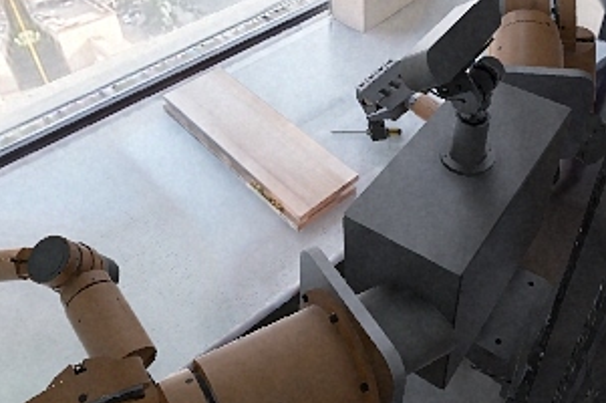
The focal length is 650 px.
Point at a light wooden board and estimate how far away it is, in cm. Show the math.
Pixel: (242, 138)
Opposite edges: (233, 173), (283, 116)
Size in the image = √((283 − 233)² + (173 − 116)²) = 76 px
Actual size ≈ 18.3 cm
Distance = focal length × actual size ÷ size in the image = 650 × 18.3 ÷ 76 = 156.5 cm
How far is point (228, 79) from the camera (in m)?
1.67
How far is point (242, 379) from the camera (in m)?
0.65
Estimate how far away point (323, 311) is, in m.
0.73
